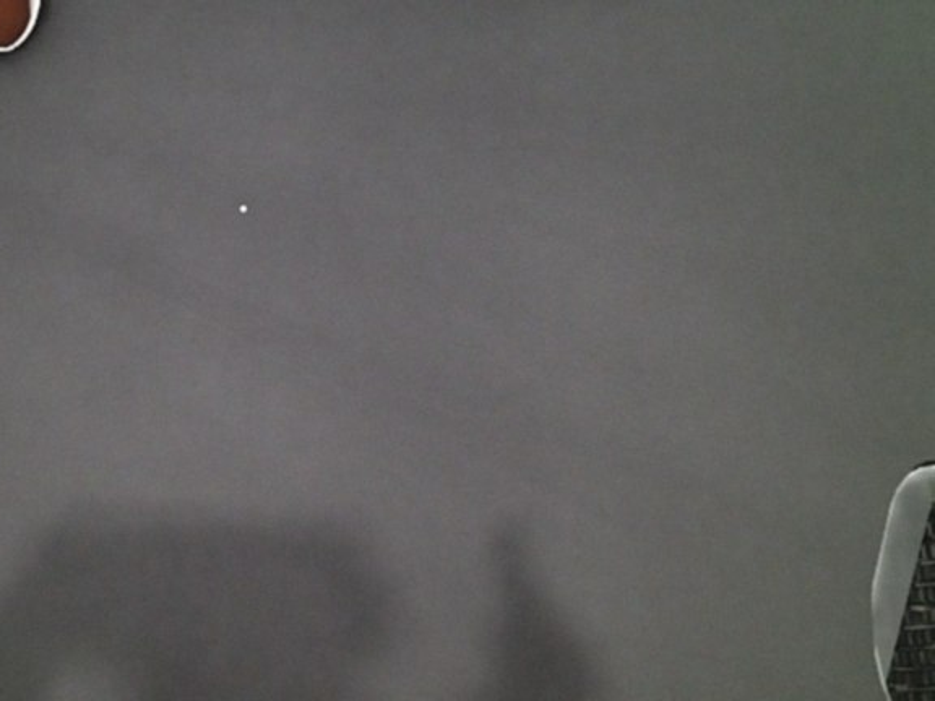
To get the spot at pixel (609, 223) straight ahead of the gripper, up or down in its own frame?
down
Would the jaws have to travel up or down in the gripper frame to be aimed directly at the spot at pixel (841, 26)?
down
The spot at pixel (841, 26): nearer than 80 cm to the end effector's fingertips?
yes
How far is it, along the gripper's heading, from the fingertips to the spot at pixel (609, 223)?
24.6 cm
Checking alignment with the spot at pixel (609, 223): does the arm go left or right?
right
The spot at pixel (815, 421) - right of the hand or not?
yes
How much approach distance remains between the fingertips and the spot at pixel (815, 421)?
19.7 cm
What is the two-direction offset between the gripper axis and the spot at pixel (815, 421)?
right: 12.4 cm and down: 10.2 cm
